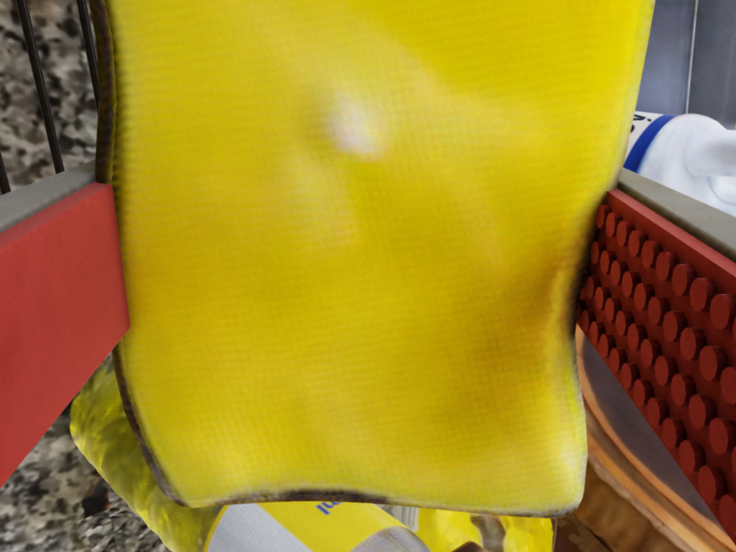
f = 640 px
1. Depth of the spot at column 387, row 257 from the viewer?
approximately 3.5 inches
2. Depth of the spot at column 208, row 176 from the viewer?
approximately 3.3 inches
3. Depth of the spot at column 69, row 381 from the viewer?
approximately 2.9 inches
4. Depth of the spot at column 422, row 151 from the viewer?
approximately 3.3 inches
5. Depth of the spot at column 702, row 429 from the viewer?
approximately 2.4 inches
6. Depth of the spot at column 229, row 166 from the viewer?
approximately 3.3 inches
